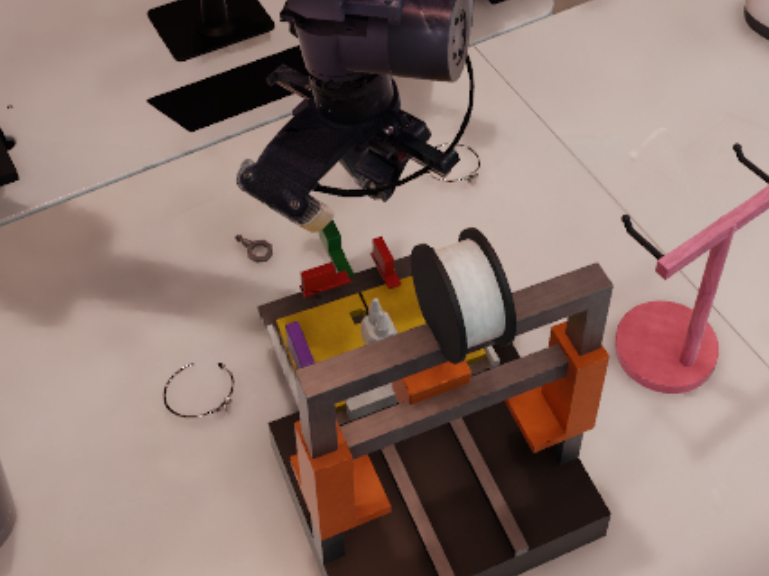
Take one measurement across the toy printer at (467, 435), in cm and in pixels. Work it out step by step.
Real size: about 22.8 cm
Opposite edges: (269, 434), (582, 437)
Apparent size = sqrt((582 - 269)^2 + (437 - 434)^2) = 313 px
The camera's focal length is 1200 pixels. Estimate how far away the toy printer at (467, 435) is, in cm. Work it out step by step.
Distance from the camera = focal length * real size / apparent size = 1200 * 22.8 / 313 = 87.4 cm
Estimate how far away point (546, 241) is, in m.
1.059
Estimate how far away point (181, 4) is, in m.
1.253
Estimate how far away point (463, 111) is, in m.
1.170
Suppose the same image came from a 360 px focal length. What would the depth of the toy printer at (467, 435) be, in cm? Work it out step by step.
Distance from the camera = focal length * real size / apparent size = 360 * 22.8 / 313 = 26.2 cm
